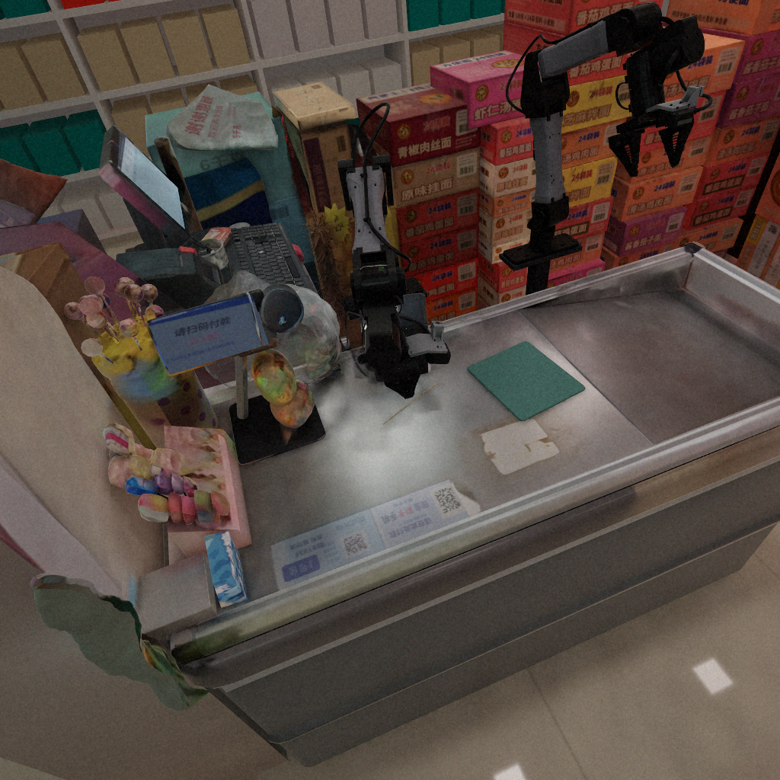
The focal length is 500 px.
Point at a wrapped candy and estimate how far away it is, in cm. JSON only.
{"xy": [155, 512], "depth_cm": 70.9}
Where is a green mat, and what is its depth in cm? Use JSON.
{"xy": [511, 385], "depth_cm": 101.2}
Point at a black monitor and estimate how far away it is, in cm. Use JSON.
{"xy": [167, 209], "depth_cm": 107.2}
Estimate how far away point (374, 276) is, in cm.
77.5
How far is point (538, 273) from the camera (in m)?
1.407
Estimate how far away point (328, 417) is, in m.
1.011
